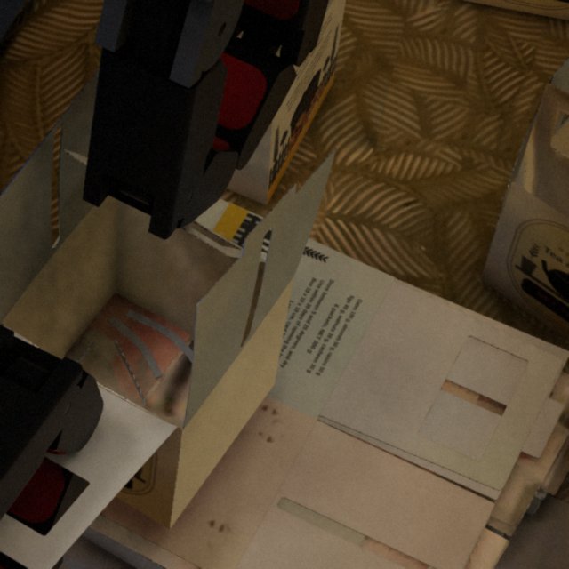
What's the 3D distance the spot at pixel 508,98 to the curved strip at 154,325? About 299 mm
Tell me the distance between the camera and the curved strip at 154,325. About 1011 mm
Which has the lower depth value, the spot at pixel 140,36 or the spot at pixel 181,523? The spot at pixel 140,36
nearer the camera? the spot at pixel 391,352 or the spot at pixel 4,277 The spot at pixel 4,277
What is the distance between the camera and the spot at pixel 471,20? About 1211 mm
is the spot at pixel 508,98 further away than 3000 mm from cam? No
